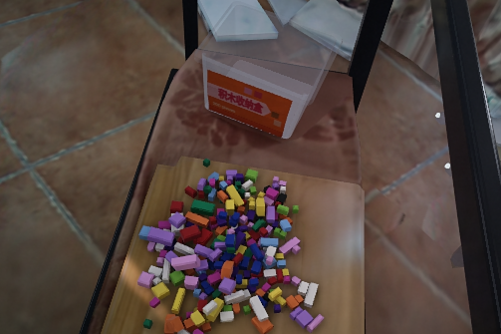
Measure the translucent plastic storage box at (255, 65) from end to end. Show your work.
Actual size ≈ 20.1 cm
Edges: (200, 44), (318, 89)
Size in pixels = √((318 − 200)² + (89 − 44)²) = 126 px
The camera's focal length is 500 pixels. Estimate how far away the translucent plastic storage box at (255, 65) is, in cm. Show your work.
Distance = focal length × actual size / size in pixels = 500 × 20.1 / 126 = 79.8 cm
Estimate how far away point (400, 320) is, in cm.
121.6
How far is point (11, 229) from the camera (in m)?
1.192
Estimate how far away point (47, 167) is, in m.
1.310
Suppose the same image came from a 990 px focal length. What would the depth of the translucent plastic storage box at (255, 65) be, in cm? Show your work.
Distance = focal length × actual size / size in pixels = 990 × 20.1 / 126 = 157.9 cm
